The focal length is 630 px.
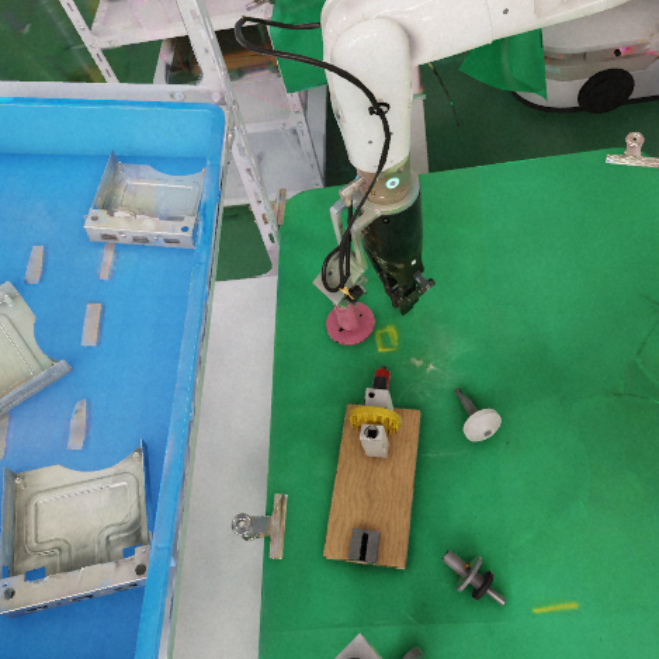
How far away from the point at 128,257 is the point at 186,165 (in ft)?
0.459

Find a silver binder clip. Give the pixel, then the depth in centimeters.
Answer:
(260, 529), 78.9 centimeters

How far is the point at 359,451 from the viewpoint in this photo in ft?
2.637

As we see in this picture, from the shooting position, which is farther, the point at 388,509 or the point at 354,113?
the point at 388,509

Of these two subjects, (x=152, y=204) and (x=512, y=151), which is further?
(x=512, y=151)

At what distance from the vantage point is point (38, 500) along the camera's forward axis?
0.542 meters

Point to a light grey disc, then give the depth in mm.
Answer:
[484, 426], 763 mm

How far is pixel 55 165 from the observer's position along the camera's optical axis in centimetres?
72.8

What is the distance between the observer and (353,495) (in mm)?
779

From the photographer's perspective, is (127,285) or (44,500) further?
(127,285)

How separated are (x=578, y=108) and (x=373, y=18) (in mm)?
1888

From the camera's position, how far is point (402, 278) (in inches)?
30.38

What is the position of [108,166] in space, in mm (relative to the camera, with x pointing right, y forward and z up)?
(-245, 702, 182)

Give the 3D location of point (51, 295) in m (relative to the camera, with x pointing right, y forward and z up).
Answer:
(-0.279, 0.643, 0.034)

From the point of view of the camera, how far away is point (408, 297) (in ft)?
2.646

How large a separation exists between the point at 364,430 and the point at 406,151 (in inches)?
12.82

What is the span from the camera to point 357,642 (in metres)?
0.502

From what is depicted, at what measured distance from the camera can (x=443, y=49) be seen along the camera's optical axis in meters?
0.492

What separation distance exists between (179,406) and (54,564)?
157mm
